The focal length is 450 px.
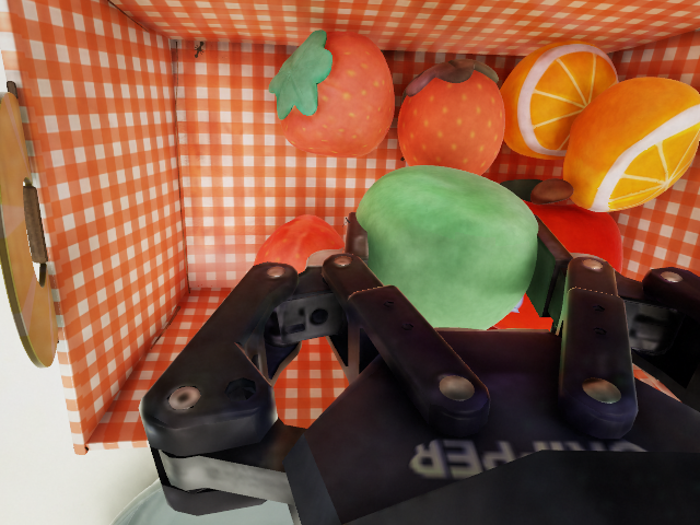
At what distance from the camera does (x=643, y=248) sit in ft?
0.713

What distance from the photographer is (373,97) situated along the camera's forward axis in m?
0.185

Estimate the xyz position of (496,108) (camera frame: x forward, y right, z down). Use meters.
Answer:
(0.196, 0.063, -0.067)

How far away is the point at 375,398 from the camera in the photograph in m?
0.086

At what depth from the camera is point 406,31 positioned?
196 mm

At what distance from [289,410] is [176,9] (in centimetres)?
16.6

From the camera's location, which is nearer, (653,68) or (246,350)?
(246,350)

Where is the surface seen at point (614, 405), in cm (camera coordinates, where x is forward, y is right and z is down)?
(7.6, 4.4, 2.4)

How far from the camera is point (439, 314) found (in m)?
0.146

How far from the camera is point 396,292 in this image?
0.106 metres

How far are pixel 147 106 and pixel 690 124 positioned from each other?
21.6 cm

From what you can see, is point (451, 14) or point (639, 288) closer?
point (639, 288)

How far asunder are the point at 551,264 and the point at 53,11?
172mm

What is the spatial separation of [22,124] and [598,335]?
16.3 cm

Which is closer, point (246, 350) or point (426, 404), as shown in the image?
point (426, 404)

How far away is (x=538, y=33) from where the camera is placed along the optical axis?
19.6cm

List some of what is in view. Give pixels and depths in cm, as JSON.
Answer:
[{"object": "strawberry plushie", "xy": [342, 100], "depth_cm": 18.1}, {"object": "orange plushie", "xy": [606, 172], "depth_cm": 18.0}, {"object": "plush strawberry", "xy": [453, 102], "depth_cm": 19.2}]

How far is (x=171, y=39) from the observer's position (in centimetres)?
20.8
